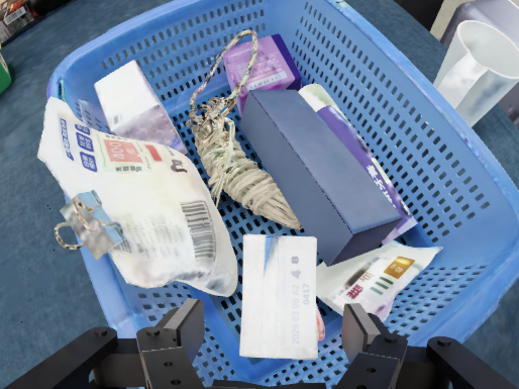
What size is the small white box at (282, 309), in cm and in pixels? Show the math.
Real size ≈ 6.3 cm
Edge pixels: (281, 358), (286, 235)
Apparent size = √((286 − 281)² + (358 − 235)²) = 123 px
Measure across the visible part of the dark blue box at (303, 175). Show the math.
Real size ≈ 6.3 cm
Edge pixels: (279, 190), (347, 148)
Apparent size = √((347 − 279)² + (190 − 148)²) = 80 px
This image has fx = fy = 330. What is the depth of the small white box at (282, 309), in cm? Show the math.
Depth = focal length × real size / apparent size = 330 × 6.3 / 123 = 16.9 cm
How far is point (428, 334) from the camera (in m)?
0.16
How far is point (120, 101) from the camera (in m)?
0.22
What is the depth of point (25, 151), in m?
0.31
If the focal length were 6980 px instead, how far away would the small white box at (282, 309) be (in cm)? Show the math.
Depth = focal length × real size / apparent size = 6980 × 6.3 / 123 = 357.5 cm
